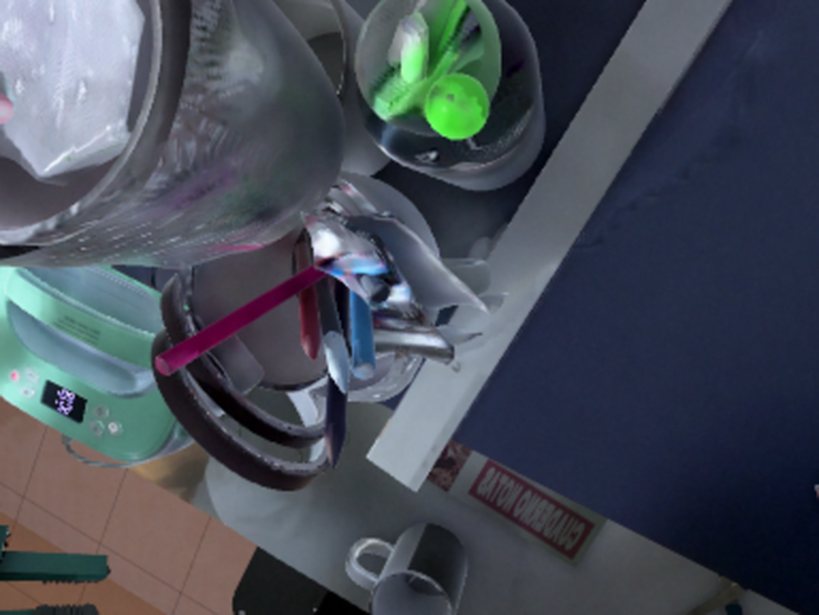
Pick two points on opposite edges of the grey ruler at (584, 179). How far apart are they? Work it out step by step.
Real size ≈ 3.1 cm
Edge pixels: (549, 158), (605, 192)
Size in pixels = √((605 − 549)² + (192 − 158)²) = 66 px
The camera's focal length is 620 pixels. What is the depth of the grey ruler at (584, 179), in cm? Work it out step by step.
Distance from the camera = focal length × real size / size in pixels = 620 × 3.1 / 66 = 29.1 cm
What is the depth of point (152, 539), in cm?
167.9
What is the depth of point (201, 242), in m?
0.179
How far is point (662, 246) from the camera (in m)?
0.297
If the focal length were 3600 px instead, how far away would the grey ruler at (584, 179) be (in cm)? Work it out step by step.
Distance from the camera = focal length × real size / size in pixels = 3600 × 3.1 / 66 = 169.1 cm
